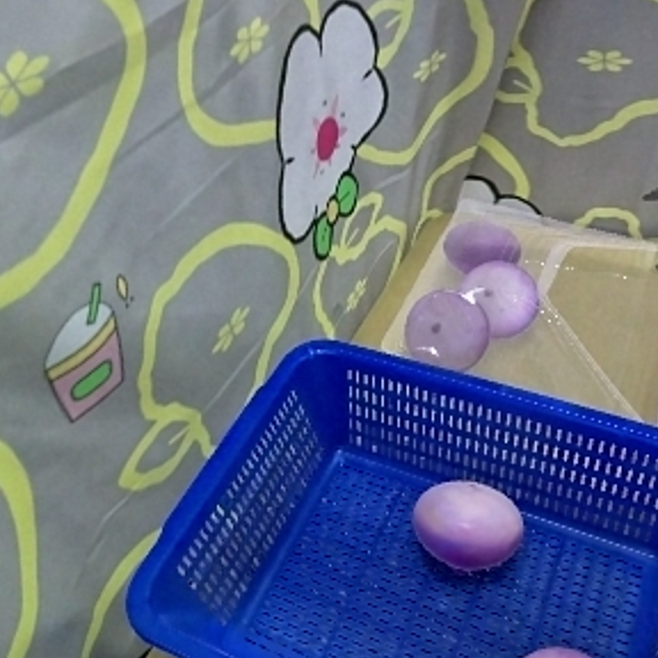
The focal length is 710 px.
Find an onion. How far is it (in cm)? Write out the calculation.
Location: (492, 535)
Edge pixels: (432, 488), (504, 560)
Size in pixels = √((504 - 432)² + (560 - 488)²) = 102 px
Actual size ≈ 7.0 cm
Depth = focal length × actual size / size in pixels = 710 × 7.0 / 102 = 48.7 cm
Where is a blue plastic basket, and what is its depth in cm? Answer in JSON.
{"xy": [321, 368], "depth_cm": 59.0}
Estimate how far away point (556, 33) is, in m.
0.699
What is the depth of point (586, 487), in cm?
52.8
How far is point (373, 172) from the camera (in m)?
0.723
